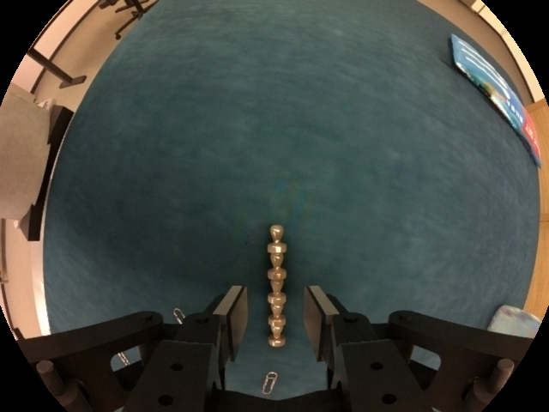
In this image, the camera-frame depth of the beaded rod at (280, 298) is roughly 111 millimetres.
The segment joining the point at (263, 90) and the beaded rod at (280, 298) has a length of 144 millimetres.
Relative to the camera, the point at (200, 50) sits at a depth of 138 millimetres.
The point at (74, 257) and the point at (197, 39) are 248 millimetres apart.
